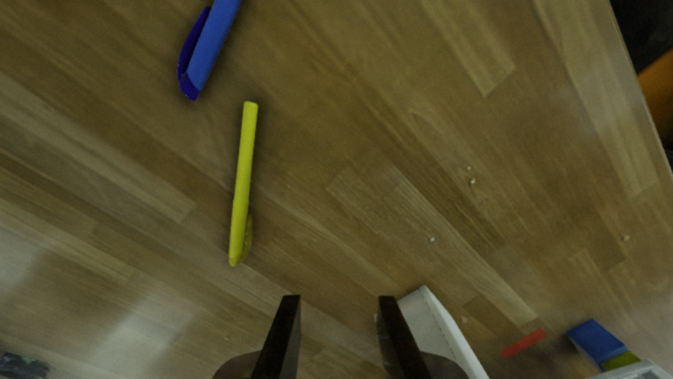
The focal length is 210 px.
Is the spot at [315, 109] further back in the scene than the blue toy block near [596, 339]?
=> No
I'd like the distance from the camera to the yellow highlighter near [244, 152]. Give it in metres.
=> I'd say 0.152 m.
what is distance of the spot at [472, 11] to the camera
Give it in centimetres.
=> Roughly 13.8 cm.
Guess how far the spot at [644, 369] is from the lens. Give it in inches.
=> Depth: 8.0 in.
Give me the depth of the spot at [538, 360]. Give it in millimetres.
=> It's 290 mm away.
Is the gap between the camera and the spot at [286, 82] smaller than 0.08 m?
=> No
